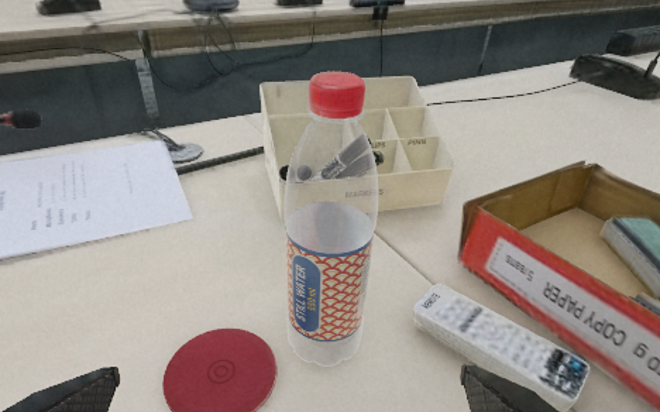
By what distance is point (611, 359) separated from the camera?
0.339 m

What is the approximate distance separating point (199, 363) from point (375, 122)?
1.253ft

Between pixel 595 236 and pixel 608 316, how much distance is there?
0.200 metres

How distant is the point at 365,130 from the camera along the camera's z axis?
0.574 meters

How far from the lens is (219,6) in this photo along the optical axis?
160.6cm

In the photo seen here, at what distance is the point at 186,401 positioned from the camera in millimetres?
299

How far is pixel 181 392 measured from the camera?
0.999ft

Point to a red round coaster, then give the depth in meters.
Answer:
(246, 373), 0.322 meters

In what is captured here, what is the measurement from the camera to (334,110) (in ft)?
0.761

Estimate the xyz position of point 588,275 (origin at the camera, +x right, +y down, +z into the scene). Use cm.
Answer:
(21.0, 5.8, 34.2)

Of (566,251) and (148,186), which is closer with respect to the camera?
(566,251)

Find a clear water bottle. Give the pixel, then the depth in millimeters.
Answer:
(318, 306), 295 millimeters

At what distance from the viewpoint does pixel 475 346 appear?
1.095 feet

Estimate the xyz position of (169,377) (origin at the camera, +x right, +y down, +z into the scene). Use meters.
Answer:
(-0.127, 0.136, 0.315)

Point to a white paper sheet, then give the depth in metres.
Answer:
[143,188], 0.532 metres

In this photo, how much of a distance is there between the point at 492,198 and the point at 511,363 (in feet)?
0.605

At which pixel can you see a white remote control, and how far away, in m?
(491, 332), 0.346 m

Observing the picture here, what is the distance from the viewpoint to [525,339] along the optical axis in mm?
342

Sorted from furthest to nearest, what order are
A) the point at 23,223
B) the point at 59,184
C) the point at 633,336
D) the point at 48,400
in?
the point at 59,184, the point at 23,223, the point at 633,336, the point at 48,400

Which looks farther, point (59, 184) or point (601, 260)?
point (59, 184)

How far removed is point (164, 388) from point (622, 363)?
363 millimetres
